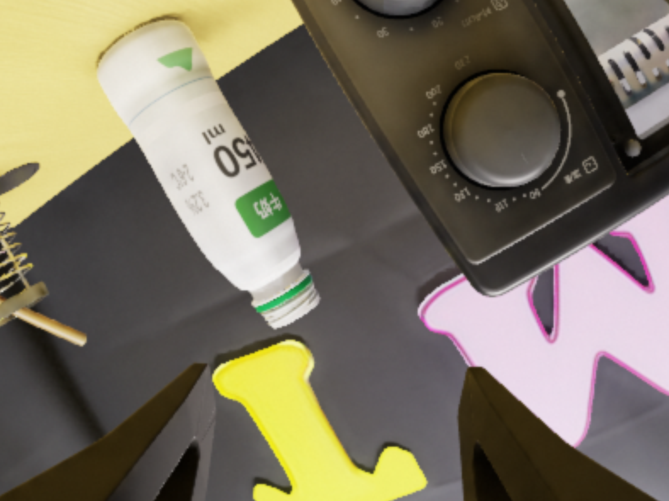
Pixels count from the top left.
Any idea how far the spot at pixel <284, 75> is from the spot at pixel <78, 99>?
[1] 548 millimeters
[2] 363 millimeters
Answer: [2]
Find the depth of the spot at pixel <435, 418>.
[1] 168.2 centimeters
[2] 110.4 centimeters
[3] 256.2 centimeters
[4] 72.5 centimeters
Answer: [4]
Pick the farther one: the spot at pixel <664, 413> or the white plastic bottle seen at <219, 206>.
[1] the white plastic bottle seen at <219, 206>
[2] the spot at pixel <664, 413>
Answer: [2]
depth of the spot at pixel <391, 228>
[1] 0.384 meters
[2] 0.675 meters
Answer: [2]
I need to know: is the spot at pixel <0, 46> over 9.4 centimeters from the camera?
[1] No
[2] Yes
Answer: [2]
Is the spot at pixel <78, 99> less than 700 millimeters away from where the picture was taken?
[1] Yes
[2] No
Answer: [1]
